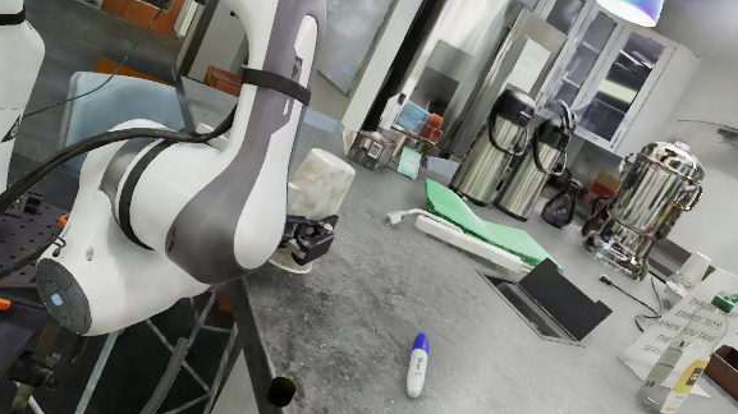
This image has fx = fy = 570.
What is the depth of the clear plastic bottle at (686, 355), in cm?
92.2
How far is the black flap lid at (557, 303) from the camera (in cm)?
118.4
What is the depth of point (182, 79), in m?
1.537
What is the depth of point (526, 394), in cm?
78.8
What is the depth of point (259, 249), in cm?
43.9
